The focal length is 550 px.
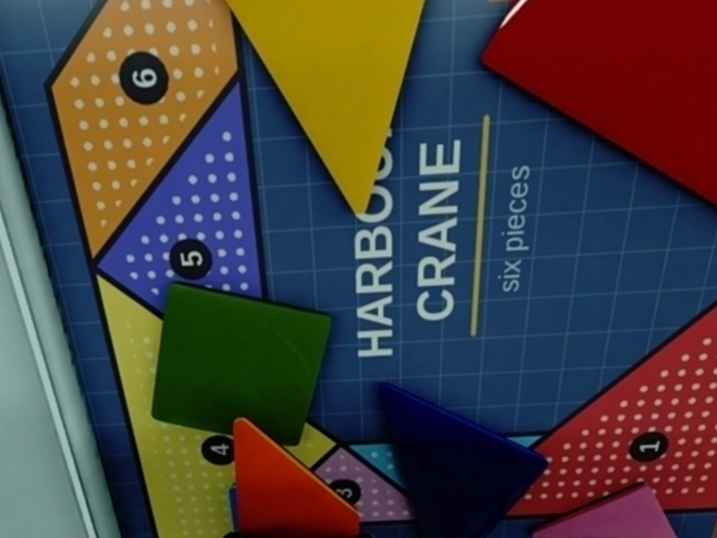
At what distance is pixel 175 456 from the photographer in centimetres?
11.5

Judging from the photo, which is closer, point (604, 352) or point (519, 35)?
point (519, 35)

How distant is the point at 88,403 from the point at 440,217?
8.0 cm

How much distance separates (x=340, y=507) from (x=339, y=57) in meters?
0.074

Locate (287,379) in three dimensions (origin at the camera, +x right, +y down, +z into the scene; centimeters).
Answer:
(-1.4, 2.2, 10.6)

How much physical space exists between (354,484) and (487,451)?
3.0cm

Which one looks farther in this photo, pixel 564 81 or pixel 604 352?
pixel 604 352

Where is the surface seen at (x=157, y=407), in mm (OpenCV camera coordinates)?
(-41, 28, 107)

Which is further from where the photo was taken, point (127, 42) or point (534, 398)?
point (534, 398)

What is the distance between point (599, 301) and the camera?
0.107 meters

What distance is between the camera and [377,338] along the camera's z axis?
0.352 feet

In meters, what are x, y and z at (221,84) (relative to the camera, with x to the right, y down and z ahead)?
(-0.023, -0.030, 0.090)

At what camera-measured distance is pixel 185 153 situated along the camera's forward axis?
3.66 inches

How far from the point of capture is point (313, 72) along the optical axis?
0.087m

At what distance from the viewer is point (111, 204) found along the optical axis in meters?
0.095

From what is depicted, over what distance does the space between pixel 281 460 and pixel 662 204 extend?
7.9cm

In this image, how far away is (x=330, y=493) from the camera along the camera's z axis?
0.302 feet

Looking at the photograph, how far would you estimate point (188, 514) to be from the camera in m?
0.121

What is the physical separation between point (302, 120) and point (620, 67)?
0.163 ft

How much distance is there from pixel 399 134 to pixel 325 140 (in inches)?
0.50

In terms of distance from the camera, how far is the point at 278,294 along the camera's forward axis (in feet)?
0.338
